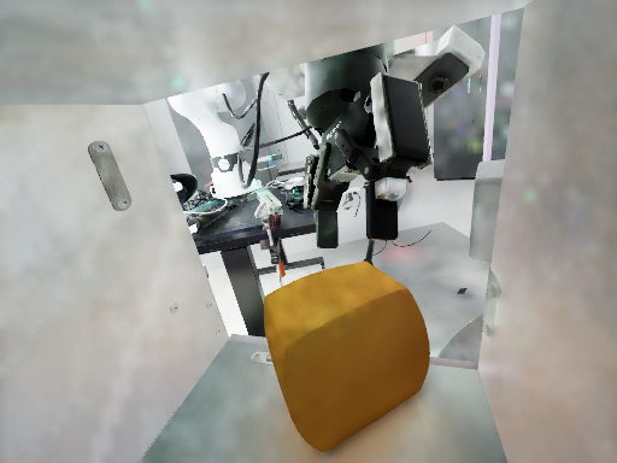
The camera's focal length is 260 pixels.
Between the large orange block at (352, 312) and the point at (145, 187), the one that comes first in depth is the large orange block at (352, 312).
In this image, the depth of the point at (151, 259) is roughly 20.1 cm.
Of the point at (294, 304) and the point at (168, 332), the one farther from the camera is the point at (168, 332).
The point at (306, 355) appears at a camera distance of 14.5 cm.
The estimated depth of the point at (292, 322) from the camera is 15.1 cm.
The segment joining the large orange block at (352, 312) and the point at (168, 332) has a length of 15.8 cm.
